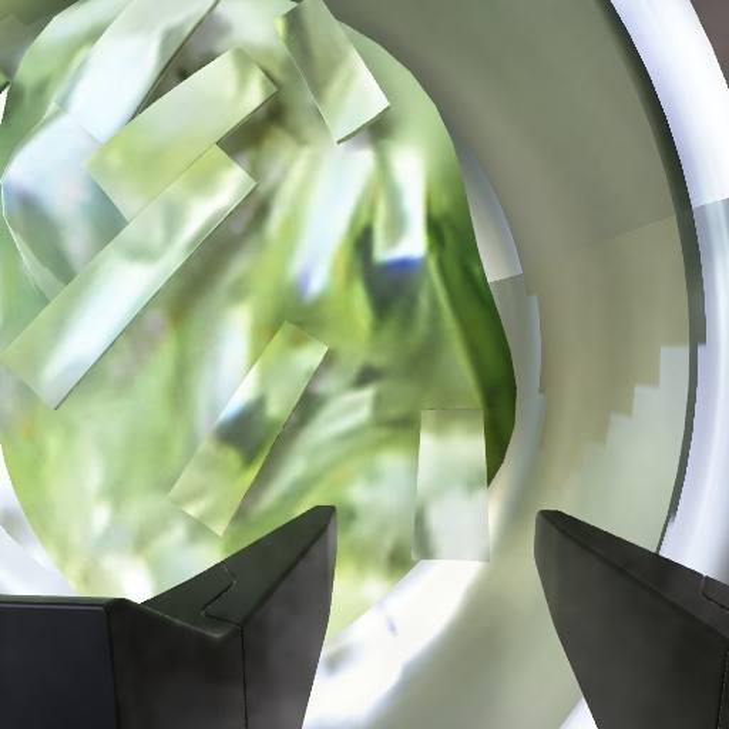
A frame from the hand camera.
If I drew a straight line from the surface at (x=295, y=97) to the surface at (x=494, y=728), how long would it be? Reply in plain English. The distance is about 205 mm.
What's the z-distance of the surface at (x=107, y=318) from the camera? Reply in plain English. About 162 mm from the camera.
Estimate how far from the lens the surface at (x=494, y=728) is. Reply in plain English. Close to 146 mm.
